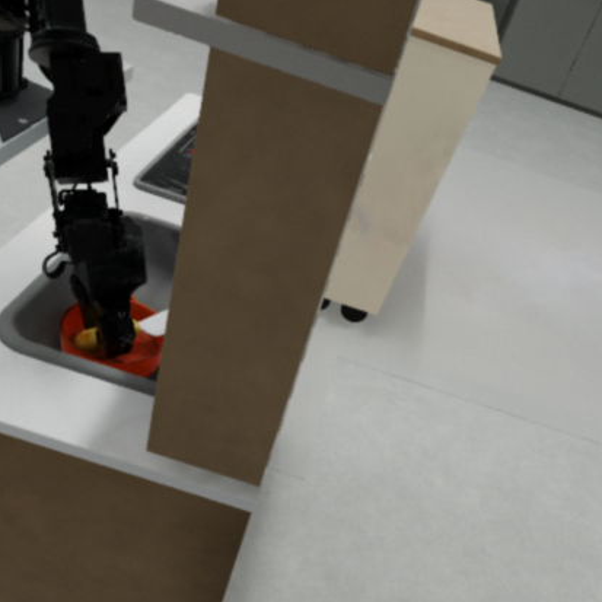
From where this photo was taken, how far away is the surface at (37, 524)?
~53.2 cm

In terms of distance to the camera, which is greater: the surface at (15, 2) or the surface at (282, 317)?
the surface at (15, 2)

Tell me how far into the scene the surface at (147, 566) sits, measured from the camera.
~53.5 cm

